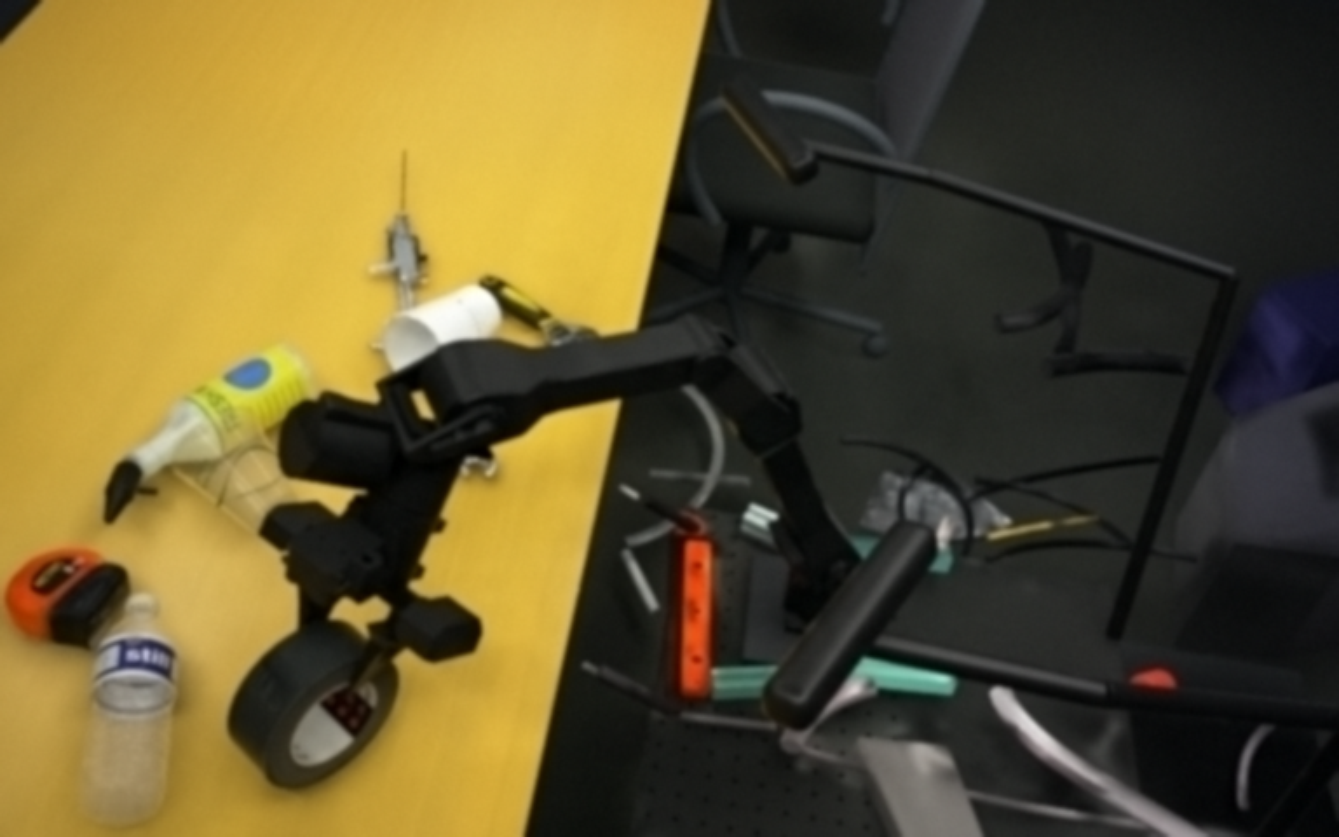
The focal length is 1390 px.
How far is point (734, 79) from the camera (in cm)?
135.9
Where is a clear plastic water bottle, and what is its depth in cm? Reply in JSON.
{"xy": [135, 787], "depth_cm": 102.0}
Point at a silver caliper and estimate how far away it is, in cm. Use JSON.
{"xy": [401, 262], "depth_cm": 155.8}
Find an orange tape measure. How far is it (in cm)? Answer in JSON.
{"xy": [68, 593], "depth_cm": 114.5}
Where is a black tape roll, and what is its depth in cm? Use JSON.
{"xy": [295, 714], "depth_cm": 102.0}
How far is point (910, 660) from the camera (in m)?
0.824
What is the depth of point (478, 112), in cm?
181.8
